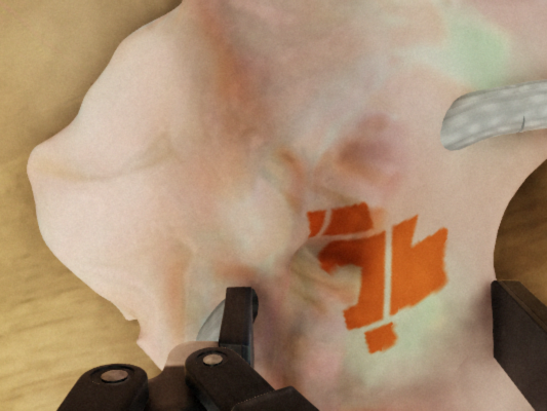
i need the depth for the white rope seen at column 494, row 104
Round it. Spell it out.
Fourteen centimetres.
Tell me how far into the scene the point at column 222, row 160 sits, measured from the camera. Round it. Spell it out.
Fifteen centimetres.
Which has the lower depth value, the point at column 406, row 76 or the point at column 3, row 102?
The point at column 406, row 76.
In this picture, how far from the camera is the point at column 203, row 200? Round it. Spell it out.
Fifteen centimetres.
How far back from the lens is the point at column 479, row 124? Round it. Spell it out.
Fourteen centimetres.
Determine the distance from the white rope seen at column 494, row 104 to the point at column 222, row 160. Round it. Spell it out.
Seven centimetres.
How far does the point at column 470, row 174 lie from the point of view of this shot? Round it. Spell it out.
Fifteen centimetres.
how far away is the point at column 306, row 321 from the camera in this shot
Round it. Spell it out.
Fourteen centimetres.
